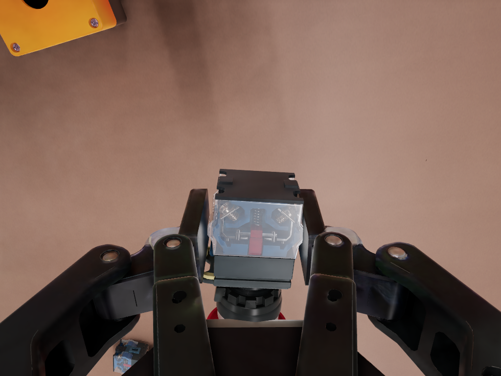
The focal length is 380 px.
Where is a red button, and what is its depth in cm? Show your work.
Position in the image: (268, 219)
Edge pixels: (210, 242), (297, 250)
Apparent size = √((297 − 210)² + (250 − 242)²) = 87 px
True size ≈ 3.3 cm
Distance = focal length × true size / apparent size = 380 × 3.3 / 87 = 14.4 cm
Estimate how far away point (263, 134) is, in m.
0.391
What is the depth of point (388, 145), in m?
0.396
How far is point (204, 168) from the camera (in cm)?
40.9
